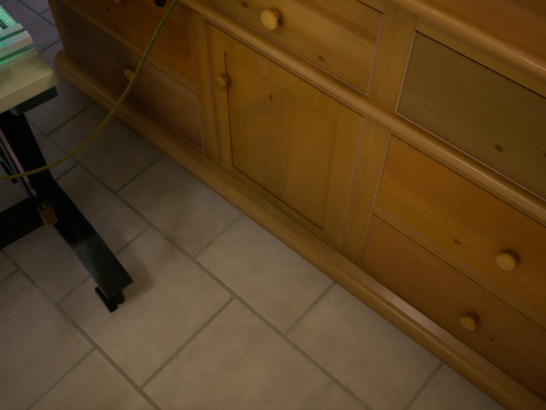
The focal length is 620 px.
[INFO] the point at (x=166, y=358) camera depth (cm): 143
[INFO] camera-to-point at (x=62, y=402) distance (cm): 138
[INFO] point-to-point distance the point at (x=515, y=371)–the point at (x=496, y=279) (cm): 28
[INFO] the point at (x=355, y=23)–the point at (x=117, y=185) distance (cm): 96
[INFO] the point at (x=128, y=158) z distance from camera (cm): 177
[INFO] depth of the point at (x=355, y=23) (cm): 98
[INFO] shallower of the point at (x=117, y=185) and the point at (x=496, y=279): point at (x=496, y=279)
